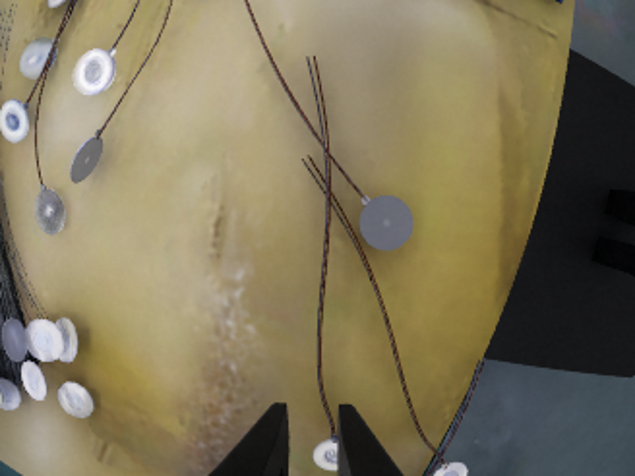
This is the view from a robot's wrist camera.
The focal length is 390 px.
The depth at point <597, 475> is one hundred centimetres.
The distance from point <355, 430> to point <577, 4> is one hundred nineteen centimetres.
Of point <577, 4> and point <41, 387>, the one farther from the camera is point <577, 4>.
The estimated depth of the white disc near <326, 451> from the camera is thirteen centimetres.
Seen from the camera, point <634, 111> lies at a depth of fifty-seven centimetres.
From where the picture was taken, point <382, 237> is about eleven centimetres away.
Checking point <620, 353> against point <355, 430>, the farther from the camera turns out to be point <620, 353>.
